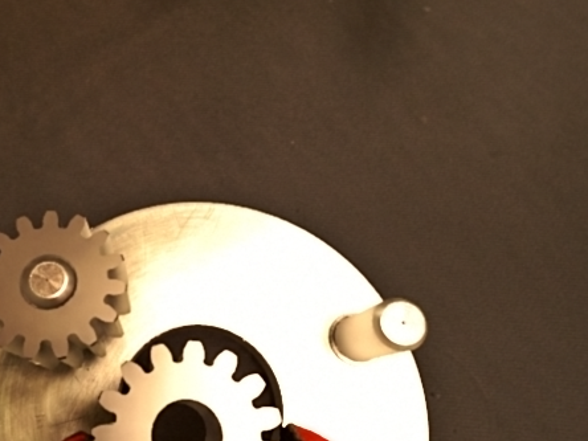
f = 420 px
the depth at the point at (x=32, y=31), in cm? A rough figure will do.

16cm.

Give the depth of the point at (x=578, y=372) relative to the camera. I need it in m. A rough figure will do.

0.17m.

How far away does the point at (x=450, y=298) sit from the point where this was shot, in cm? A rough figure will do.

17cm.

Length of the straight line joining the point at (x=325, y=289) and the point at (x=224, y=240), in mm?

36mm.

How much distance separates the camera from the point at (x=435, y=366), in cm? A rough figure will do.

16cm.

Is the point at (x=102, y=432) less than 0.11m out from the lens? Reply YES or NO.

YES.

